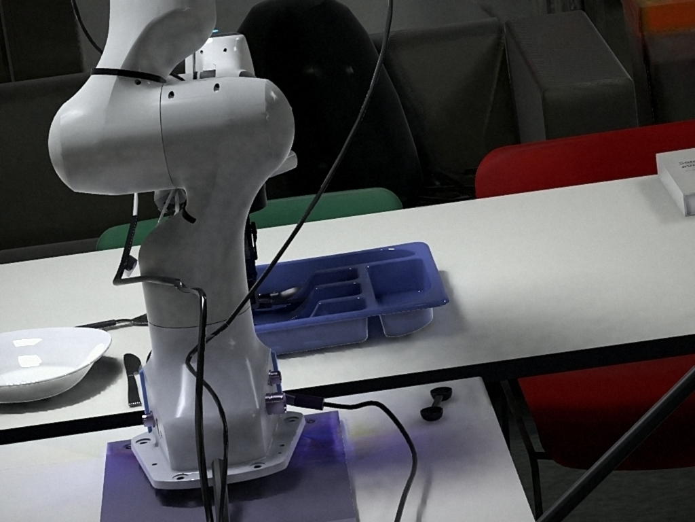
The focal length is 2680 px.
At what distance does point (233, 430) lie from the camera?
8.999ft

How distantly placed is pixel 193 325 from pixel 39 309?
87.0 centimetres

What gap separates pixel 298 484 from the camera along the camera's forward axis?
275.8cm

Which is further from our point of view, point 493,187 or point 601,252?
point 493,187

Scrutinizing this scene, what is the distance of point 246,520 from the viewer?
2.679m

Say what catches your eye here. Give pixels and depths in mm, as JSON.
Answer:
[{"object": "white plate", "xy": [62, 352], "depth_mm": 3355}, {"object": "knife", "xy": [133, 393], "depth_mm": 3201}]

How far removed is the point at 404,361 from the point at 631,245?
48.3cm

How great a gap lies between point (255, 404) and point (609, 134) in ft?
4.795

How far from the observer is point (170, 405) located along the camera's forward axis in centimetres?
276.3

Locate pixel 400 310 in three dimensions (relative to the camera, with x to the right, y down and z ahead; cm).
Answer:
(6.5, 6.0, 326.0)

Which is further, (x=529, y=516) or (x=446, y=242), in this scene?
(x=446, y=242)

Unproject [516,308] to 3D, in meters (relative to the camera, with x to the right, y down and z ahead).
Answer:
(0.211, 0.059, 3.349)

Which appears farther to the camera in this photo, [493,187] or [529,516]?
[493,187]

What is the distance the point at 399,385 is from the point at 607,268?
43.0 centimetres

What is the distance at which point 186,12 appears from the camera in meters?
2.774

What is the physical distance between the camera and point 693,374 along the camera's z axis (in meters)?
2.371

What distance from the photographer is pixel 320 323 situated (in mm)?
3257

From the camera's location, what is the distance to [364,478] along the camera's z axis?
2781 mm
